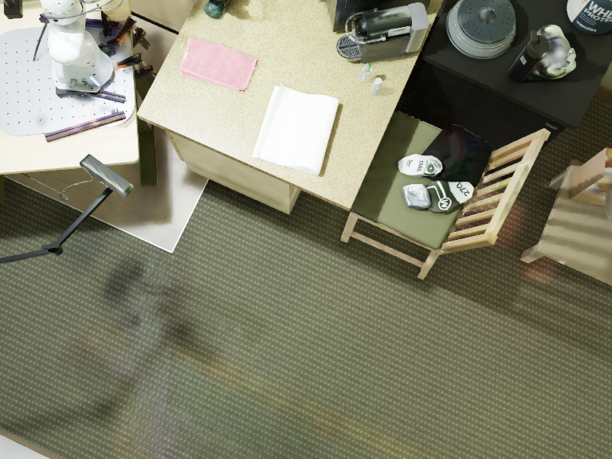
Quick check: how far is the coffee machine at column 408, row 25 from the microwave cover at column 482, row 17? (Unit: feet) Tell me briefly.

Somewhere around 1.2 ft.

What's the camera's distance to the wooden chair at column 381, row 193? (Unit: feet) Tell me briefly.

The camera is 9.0 ft from the wooden chair at column 381, row 193.

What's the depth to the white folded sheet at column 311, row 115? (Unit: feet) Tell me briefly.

Estimated at 8.4 ft.

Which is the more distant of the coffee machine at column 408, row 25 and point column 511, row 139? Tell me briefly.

Point column 511, row 139 is more distant.

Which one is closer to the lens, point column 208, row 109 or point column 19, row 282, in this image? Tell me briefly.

Point column 208, row 109 is nearer.

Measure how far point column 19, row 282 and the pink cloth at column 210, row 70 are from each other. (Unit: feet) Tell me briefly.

I get 4.8 ft.

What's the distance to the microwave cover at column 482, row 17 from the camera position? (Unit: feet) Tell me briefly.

I'd estimate 8.7 ft.

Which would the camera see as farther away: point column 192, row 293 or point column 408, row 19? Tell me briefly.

Looks like point column 192, row 293.

